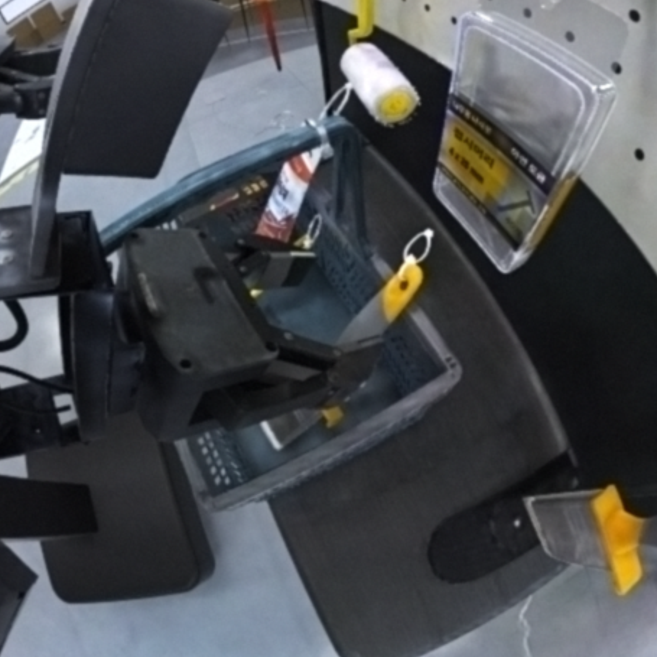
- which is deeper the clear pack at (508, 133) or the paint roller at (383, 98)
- the paint roller
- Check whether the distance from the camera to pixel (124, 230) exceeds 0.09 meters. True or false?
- true
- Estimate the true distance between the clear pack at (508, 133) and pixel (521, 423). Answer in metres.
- 0.342 meters
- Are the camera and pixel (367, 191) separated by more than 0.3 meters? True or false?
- true
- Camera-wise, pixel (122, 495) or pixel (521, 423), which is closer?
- pixel (521, 423)
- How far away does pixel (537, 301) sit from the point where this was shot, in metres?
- 0.334 meters
